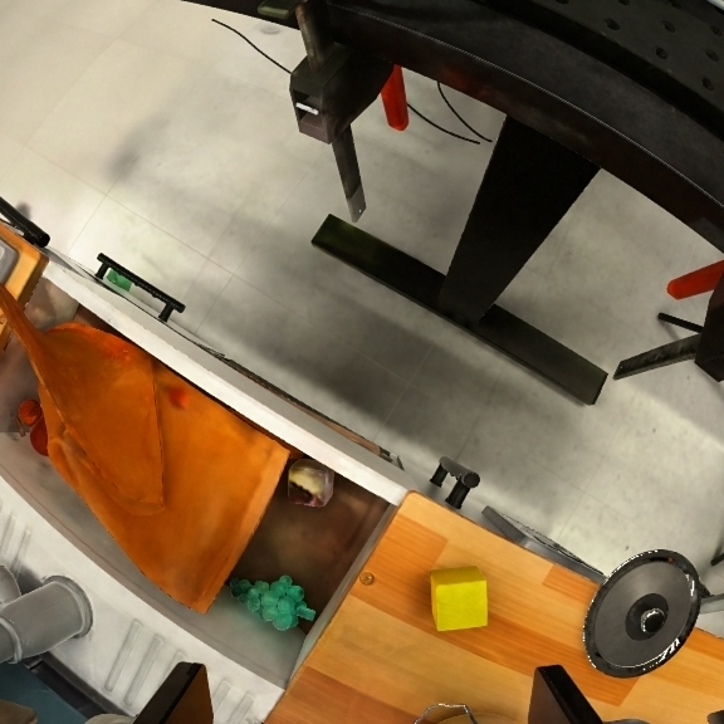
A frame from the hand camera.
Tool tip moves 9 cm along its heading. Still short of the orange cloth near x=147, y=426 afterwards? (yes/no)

Yes

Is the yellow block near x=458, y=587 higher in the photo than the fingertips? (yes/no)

Yes.

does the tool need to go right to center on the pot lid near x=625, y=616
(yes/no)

Yes

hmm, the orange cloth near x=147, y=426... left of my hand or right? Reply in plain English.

From the hand's current position, the orange cloth near x=147, y=426 is to the left.

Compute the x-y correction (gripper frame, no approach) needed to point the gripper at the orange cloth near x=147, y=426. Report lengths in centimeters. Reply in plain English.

The sideways and vertical offset from the gripper's axis to the orange cloth near x=147, y=426 is 15.8 cm left and 5.6 cm up.

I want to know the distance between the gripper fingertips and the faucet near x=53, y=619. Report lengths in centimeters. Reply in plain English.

Measured from the fingertips, the faucet near x=53, y=619 is 25.1 cm away.

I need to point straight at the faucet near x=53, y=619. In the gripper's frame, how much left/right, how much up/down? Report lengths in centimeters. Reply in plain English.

To line the gripper up with the faucet near x=53, y=619 in its own frame, it should move 20.9 cm left and 7.1 cm down.

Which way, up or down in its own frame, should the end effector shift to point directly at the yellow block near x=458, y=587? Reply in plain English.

In the gripper frame, pointing straight at the yellow block near x=458, y=587 requires the gripper to move down.

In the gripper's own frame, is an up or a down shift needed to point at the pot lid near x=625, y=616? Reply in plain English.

To aim directly at the pot lid near x=625, y=616, the end effector must shift, in its own frame, down.

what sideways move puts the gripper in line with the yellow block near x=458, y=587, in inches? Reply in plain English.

The horizontal offset in the image from the tool tip to the yellow block near x=458, y=587 is 1.8 in right.

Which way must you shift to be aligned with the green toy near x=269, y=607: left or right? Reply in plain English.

In this image, the green toy near x=269, y=607 sits on the gripper's left.

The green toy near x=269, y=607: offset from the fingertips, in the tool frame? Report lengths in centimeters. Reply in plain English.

Using the gripper's own axes, the move from the fingertips to the green toy near x=269, y=607 is 8.0 cm left, 8.5 cm down and 21.8 cm forward.

